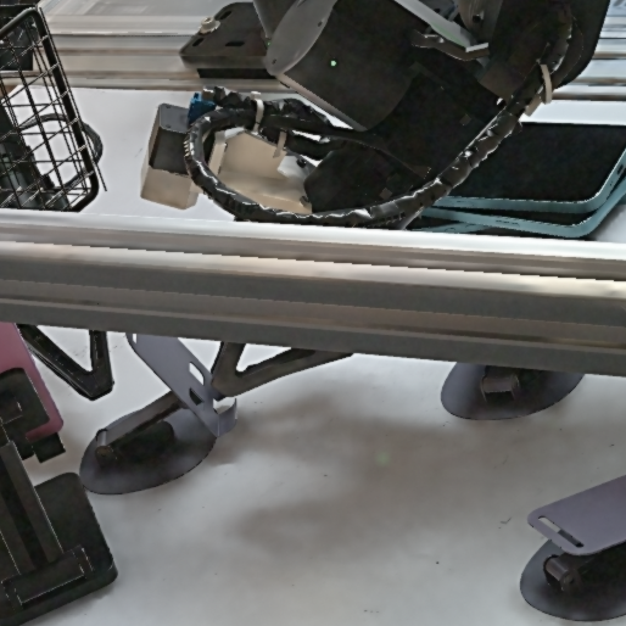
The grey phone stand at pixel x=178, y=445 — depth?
approximately 1.76 m

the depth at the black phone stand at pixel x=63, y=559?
approximately 1.66 m

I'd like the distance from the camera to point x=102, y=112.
approximately 2.16 m

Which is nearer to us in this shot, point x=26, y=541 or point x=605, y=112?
point x=26, y=541

